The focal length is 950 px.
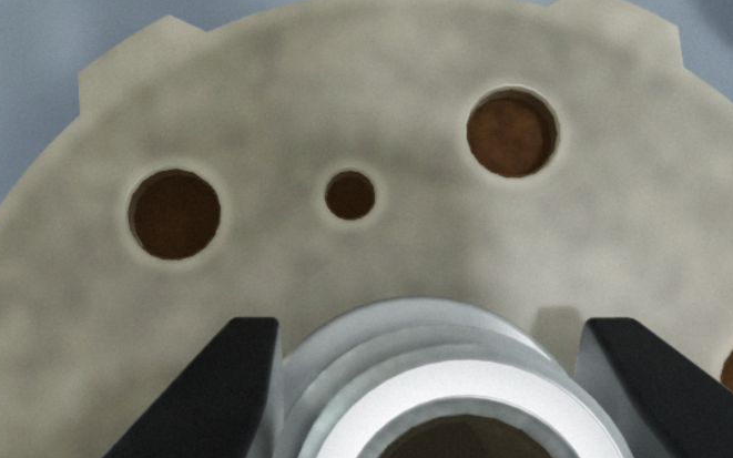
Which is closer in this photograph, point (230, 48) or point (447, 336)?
point (447, 336)

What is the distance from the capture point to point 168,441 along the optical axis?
0.06 meters

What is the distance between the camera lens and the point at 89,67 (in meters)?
0.10

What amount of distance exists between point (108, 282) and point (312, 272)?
0.02m

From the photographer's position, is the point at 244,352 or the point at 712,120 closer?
the point at 244,352

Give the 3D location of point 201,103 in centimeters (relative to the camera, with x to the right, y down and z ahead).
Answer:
(-1.7, -1.3, 9.5)

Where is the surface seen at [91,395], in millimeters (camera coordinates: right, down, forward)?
(-26, 16, 90)

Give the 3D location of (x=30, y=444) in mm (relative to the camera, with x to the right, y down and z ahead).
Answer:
(-32, 20, 90)

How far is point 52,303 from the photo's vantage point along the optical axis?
0.301ft

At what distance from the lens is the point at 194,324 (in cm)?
9.2

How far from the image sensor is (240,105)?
95 millimetres

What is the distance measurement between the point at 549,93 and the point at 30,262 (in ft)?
0.18

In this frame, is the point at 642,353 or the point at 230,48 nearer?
the point at 642,353

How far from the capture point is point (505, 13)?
0.10 m

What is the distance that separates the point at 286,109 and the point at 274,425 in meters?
0.04

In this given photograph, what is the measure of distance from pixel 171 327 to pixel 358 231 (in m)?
0.02

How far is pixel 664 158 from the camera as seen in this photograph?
0.10 metres

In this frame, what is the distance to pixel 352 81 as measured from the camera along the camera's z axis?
0.315ft

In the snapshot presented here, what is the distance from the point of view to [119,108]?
3.73 inches

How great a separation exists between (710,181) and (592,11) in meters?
0.02
